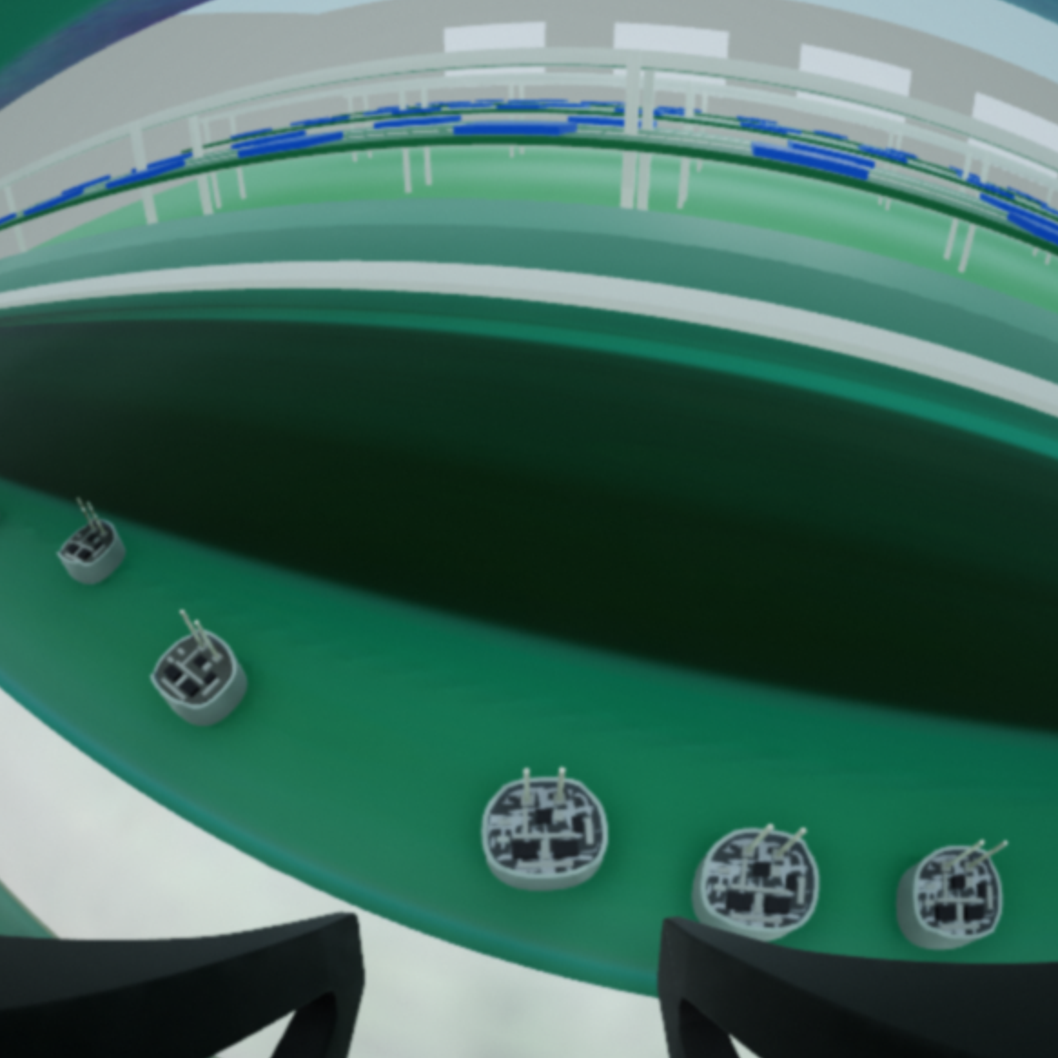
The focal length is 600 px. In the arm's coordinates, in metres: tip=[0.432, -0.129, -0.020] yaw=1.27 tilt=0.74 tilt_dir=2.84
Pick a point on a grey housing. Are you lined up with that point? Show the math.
Grey housing: pixel (915, 928)
Where the gripper would land if it went straight down: (515, 979)
Offset right in the picture ≈ 0.095 m
Offset up in the picture ≈ -0.001 m
Picture right, in the arm's axes = (cos(yaw), sin(yaw)) = (cos(1.27), sin(1.27)) = (0.296, 0.955)
Picture up, in the arm's axes = (-sin(yaw), cos(yaw)) = (-0.955, 0.296)
Move = offset right × picture right + offset up × picture up = 0.095 × (0.296, 0.955) + (-0.001) × (-0.955, 0.296) = (0.029, 0.090) m
Goal = tip + move = (0.432, -0.129) + (0.029, 0.090) = (0.461, -0.039) m
Distance to move = √(0.029² + 0.090²) = 0.095 m
Lined up (within 0.02 m)? 0.095 ≥ 0.02, so no
